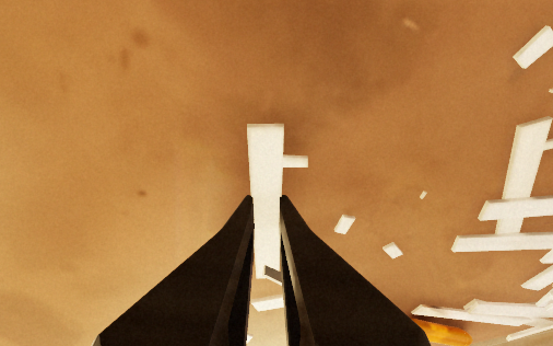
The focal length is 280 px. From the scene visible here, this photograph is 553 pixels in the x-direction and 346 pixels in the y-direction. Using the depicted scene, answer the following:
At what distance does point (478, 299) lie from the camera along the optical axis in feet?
0.647

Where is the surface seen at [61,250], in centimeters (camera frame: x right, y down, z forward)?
(-11.9, 4.3, 15.4)

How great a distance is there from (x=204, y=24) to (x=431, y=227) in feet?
0.493

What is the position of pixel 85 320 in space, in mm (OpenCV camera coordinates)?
(-135, 104, 197)

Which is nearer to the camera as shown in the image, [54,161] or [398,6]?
[398,6]

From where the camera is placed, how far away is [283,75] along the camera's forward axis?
104mm

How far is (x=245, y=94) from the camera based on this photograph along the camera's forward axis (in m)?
0.108

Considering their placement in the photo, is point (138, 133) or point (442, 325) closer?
point (138, 133)

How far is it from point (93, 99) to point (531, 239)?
0.228 metres

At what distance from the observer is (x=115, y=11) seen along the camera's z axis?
0.090 m

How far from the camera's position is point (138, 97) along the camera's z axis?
0.351ft

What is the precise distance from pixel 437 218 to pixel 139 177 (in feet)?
0.508

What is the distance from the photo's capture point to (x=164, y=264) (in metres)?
0.165

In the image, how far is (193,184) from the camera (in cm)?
13.2

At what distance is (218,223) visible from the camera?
0.148 m

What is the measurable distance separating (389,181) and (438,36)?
6.4 cm

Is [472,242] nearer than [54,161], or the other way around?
[54,161]
